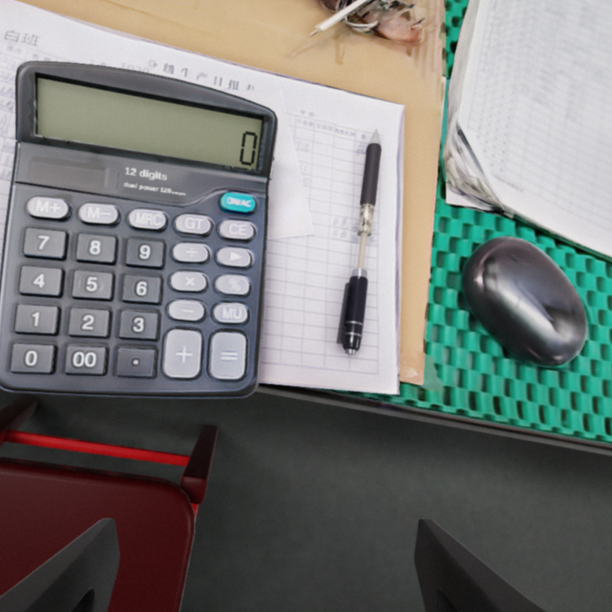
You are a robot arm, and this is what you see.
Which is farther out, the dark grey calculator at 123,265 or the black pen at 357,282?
black pen
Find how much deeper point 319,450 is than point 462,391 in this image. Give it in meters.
0.733
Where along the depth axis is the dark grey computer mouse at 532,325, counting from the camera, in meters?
0.279
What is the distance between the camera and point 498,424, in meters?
0.288
